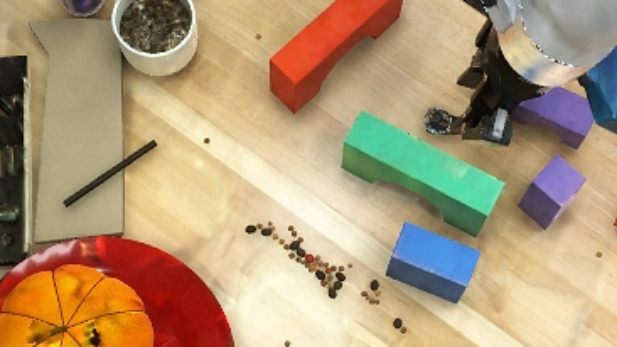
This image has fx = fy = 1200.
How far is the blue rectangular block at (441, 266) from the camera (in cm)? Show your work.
Real size ≈ 7.4 cm
Opposite edges: (394, 248), (470, 278)
Apparent size = √((470 - 394)² + (278 - 248)²) = 82 px
Distance = focal length × real size / apparent size = 1200 × 7.4 / 82 = 108.3 cm
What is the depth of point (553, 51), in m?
0.939
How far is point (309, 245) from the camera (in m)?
1.170
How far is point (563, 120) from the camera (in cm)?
116.5
